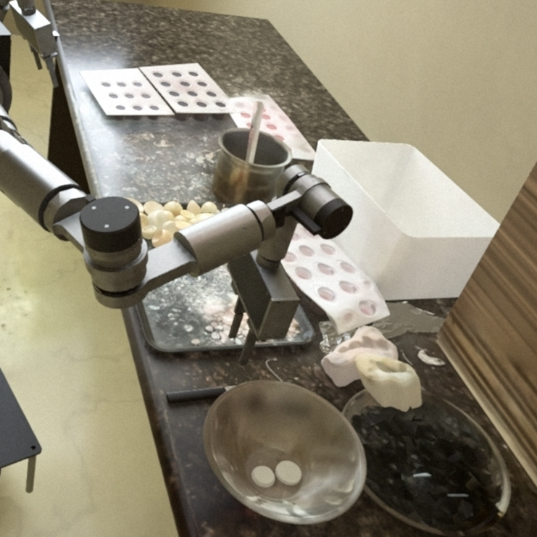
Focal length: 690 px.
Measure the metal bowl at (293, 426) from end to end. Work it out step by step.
Physical size ≈ 24.4 cm
Opposite edges: (207, 413), (362, 490)
Size in pixels = √((362 − 207)² + (490 − 413)²) = 173 px
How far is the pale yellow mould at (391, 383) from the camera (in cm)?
118.3
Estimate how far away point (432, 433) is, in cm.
113.7
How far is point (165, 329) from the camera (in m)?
1.229
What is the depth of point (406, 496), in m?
1.045
